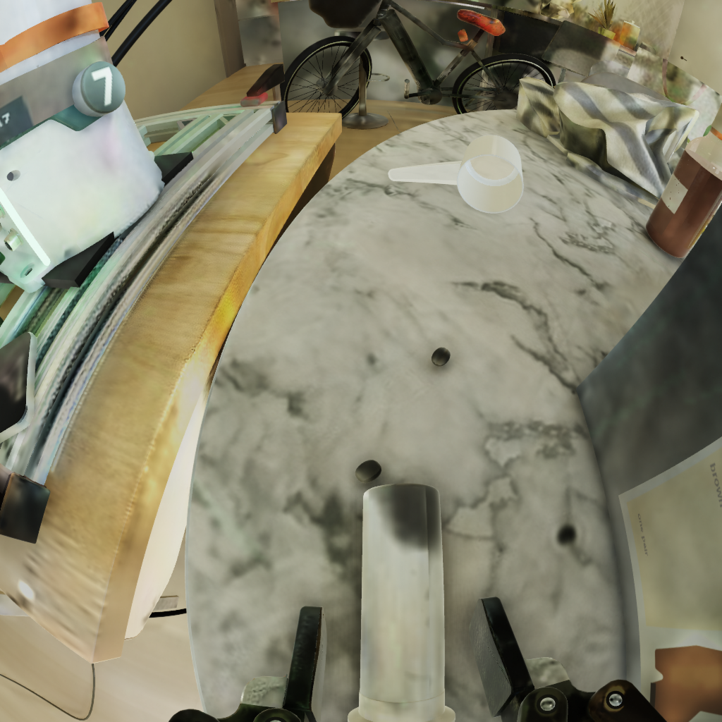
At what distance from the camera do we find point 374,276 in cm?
19.8

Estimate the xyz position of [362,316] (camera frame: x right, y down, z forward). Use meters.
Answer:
(0.001, -0.023, 0.182)

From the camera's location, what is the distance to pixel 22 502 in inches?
5.03

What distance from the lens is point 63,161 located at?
0.154 meters

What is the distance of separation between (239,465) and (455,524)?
0.091 meters

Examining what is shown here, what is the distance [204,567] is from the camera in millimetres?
117

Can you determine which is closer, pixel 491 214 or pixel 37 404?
pixel 37 404

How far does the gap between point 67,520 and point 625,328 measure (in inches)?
13.81

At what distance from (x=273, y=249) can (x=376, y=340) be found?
0.092 meters

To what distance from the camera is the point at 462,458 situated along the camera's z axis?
14.2 centimetres

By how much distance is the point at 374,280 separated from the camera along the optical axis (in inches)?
7.70

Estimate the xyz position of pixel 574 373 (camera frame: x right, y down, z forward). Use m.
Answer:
(0.110, 0.006, 0.164)

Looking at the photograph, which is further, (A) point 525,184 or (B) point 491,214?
(A) point 525,184

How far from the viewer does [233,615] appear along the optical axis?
0.108m

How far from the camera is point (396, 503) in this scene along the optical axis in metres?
0.108

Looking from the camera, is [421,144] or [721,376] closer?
[721,376]

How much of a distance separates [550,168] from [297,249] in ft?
0.873

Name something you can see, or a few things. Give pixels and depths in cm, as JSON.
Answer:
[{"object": "whitish cylindrical container", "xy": [397, 509], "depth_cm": 10.7}, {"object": "plastic measuring scoop", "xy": [482, 175], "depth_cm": 25.4}, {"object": "red capped bottle", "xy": [692, 189], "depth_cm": 17.2}, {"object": "striped cloth", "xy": [603, 133], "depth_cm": 24.8}]
